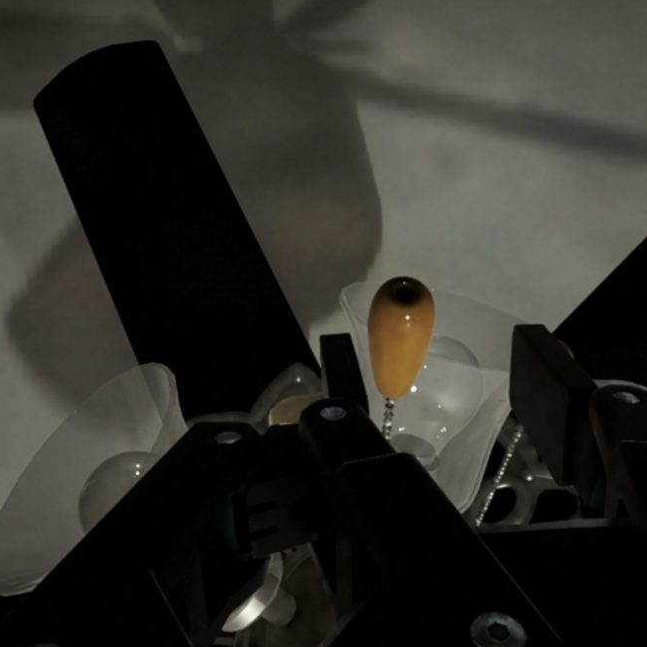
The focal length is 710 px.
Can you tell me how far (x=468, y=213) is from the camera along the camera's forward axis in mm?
1039

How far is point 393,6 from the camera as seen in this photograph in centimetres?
137.2

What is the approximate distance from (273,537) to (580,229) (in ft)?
3.248

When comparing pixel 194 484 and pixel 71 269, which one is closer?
pixel 194 484

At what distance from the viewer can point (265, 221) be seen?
1030 millimetres

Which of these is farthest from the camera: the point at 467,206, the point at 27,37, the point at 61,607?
the point at 27,37

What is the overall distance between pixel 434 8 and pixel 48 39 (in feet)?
2.389

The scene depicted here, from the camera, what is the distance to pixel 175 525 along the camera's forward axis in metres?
0.096

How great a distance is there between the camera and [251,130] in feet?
3.775

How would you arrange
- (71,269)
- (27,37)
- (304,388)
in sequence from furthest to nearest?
(27,37), (71,269), (304,388)

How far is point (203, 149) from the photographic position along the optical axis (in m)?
0.670

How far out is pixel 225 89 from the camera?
1.216m

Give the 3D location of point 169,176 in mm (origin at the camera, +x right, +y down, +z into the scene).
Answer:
(-144, -137, 663)

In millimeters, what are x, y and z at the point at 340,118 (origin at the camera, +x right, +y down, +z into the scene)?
(28, -339, 1170)

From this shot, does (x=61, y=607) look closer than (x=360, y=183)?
Yes

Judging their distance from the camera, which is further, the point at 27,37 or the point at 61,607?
the point at 27,37

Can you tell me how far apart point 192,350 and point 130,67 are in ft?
1.146

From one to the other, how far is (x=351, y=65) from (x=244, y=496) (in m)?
1.241

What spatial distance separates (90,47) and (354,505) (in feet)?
4.506

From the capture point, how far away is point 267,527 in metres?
0.120

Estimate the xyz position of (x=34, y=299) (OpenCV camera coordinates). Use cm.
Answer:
(-38.3, -3.1, 94.6)

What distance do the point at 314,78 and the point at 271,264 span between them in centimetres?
43.1

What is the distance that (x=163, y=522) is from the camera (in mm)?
97
